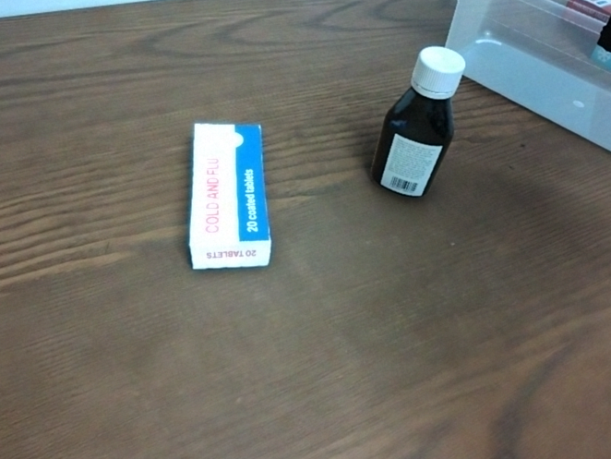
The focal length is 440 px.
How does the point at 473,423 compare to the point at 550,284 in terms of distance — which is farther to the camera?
the point at 550,284

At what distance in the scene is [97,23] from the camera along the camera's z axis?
1.564 feet

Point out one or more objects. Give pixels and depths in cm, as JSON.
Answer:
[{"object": "white box", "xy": [229, 189], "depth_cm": 30.2}, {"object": "dark bottle", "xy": [420, 138], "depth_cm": 30.3}]

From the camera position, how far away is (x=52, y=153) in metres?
0.349

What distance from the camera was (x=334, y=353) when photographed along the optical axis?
264 mm

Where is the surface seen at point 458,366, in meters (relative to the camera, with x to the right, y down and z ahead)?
(0.094, 0.084, 0.265)

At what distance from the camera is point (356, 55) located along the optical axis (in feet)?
1.586

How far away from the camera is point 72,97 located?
0.395m

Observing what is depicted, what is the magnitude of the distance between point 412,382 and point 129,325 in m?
0.172

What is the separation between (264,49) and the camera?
47.4 cm

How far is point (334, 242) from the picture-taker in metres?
0.317

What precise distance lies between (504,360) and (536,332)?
34 mm

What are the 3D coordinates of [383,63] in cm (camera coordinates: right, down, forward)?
(8.6, -18.3, 47.9)

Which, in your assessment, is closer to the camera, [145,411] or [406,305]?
[145,411]

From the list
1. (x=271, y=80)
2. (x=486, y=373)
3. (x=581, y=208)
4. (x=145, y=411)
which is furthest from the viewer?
(x=271, y=80)

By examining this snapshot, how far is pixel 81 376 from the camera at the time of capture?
24.4 centimetres

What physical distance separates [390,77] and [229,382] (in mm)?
355

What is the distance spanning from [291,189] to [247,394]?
16.2 cm
